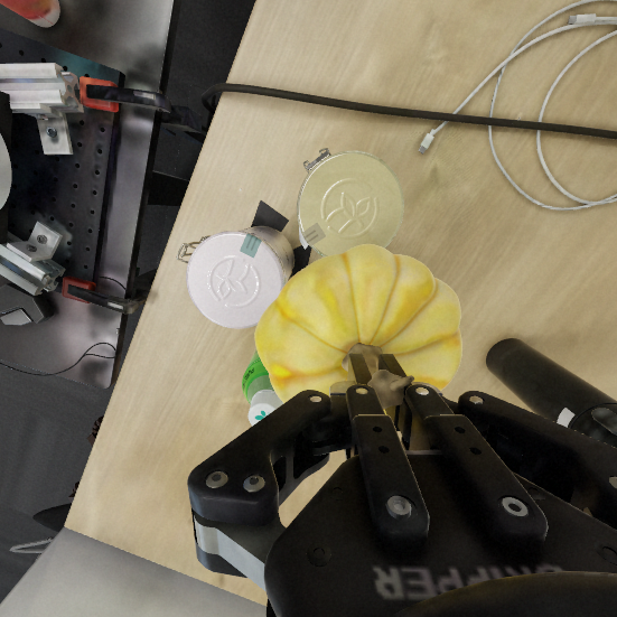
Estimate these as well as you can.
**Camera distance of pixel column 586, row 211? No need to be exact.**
44cm

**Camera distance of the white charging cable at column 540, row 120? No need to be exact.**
41cm

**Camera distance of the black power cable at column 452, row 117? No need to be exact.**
40cm

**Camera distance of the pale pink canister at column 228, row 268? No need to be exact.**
30cm

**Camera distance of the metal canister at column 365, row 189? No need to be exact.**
28cm

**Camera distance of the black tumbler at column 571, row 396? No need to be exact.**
34cm

